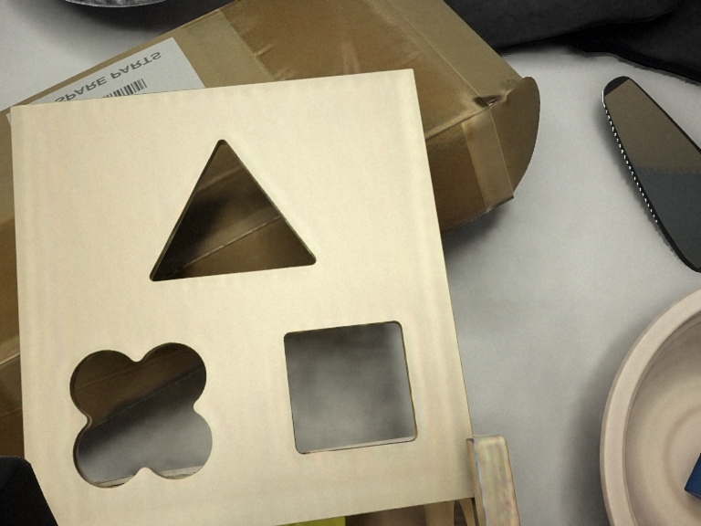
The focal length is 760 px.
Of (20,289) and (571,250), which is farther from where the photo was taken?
(571,250)

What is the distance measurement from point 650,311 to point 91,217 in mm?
259

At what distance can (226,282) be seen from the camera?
22.4 cm

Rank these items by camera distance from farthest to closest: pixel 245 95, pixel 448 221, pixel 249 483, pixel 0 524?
pixel 448 221
pixel 245 95
pixel 249 483
pixel 0 524

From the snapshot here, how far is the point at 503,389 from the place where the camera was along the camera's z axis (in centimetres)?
35.0

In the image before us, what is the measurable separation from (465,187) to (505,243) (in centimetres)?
8.3

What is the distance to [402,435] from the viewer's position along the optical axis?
1.126 feet

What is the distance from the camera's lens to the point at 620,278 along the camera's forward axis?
0.364 m

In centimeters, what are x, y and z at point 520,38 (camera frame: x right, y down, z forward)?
(8.3, -10.9, 37.1)

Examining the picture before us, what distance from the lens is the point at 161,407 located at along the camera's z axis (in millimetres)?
341

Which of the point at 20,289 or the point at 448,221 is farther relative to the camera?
the point at 448,221

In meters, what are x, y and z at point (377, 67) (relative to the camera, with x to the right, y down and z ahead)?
(0.011, -0.076, 0.298)

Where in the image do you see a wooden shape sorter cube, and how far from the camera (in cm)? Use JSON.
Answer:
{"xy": [100, 252], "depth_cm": 22.4}

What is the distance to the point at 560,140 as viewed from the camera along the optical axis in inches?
14.87

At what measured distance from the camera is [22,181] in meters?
0.228

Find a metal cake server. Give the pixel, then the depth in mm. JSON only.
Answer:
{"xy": [648, 129], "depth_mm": 368}

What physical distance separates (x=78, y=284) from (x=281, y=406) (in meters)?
0.069

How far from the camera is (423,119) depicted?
0.916 ft

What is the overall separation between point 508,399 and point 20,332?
21.6cm
